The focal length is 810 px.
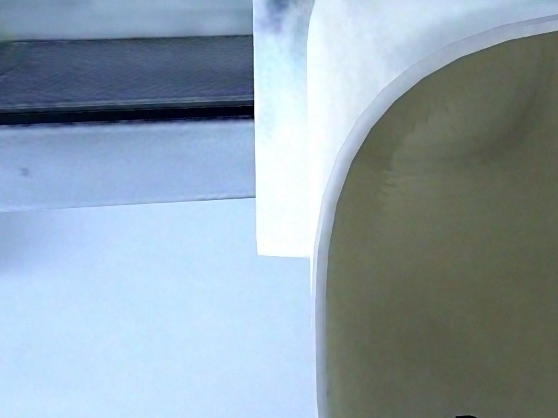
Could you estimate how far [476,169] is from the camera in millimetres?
285

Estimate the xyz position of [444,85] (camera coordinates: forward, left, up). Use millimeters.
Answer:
(280, -58, 44)

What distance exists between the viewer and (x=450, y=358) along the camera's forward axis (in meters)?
0.201

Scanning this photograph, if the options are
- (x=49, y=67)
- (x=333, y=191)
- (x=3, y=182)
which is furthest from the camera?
(x=49, y=67)

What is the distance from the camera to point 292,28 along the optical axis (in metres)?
0.269

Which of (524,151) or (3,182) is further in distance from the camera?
(3,182)

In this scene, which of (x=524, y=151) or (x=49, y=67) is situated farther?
(x=49, y=67)

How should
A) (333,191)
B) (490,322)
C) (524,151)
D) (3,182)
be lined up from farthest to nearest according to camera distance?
(3,182) → (524,151) → (490,322) → (333,191)

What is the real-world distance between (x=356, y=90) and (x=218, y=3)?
19.89 inches

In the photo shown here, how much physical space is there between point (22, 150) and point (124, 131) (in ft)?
0.201

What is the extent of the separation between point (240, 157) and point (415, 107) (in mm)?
235

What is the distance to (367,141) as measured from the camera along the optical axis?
0.945ft

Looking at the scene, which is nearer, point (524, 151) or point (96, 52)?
point (524, 151)

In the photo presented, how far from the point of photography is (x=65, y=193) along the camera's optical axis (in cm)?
50.8

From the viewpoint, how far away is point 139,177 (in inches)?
19.98

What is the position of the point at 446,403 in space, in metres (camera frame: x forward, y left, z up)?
(0.187, -0.039, -0.045)

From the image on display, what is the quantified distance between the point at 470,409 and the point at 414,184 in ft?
0.356

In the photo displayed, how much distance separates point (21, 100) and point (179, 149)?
103 mm

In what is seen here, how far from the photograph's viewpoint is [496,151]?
0.941 feet

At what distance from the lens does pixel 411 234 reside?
25.0 centimetres

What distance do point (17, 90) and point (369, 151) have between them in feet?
1.026

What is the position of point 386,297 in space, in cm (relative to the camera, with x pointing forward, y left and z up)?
(21.7, -2.9, -2.4)

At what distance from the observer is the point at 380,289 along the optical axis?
0.220 metres
